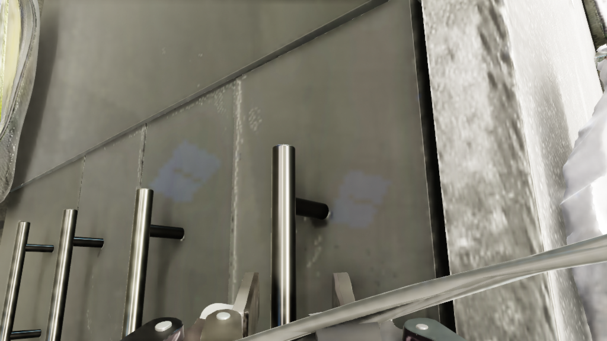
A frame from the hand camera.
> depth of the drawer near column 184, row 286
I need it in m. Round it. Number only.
0.30
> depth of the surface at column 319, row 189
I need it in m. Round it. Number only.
0.23
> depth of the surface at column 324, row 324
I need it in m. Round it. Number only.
0.09
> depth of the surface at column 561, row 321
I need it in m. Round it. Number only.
0.13
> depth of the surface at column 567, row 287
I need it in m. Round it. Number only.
0.15
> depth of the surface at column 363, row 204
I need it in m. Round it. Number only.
0.21
